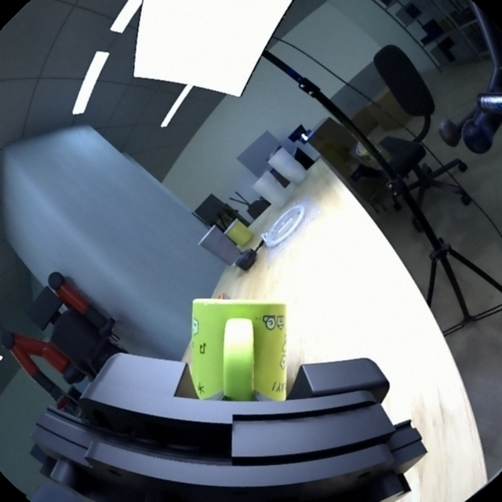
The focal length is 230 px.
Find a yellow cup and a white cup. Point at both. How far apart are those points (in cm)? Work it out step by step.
Yellow cup: at (241, 234), depth ≈ 83.8 cm
White cup: at (265, 187), depth ≈ 76.6 cm
Difference in the image plane ≈ 17.6 cm
Depth difference = 83.8 - 76.6 = 7.2 cm
Total distance = sqrt(difference in the image plane^2 + depth difference^2) = sqrt(17.6^2 + 7.2^2) = 19.0 cm
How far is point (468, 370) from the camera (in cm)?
43.0
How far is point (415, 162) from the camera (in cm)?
79.2
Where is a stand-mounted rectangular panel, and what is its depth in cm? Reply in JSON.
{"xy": [215, 30], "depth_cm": 26.4}
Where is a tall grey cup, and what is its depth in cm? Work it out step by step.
Location: (216, 246)
Edges: (215, 256), (228, 238)
Span in pixels = sqrt((228 - 215)^2 + (256 - 238)^2) = 22 px
Actual span ≈ 7.2 cm
Distance = focal length * actual span / span in pixels = 230 * 7.2 / 22 = 75.3 cm
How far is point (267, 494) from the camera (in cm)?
2.1
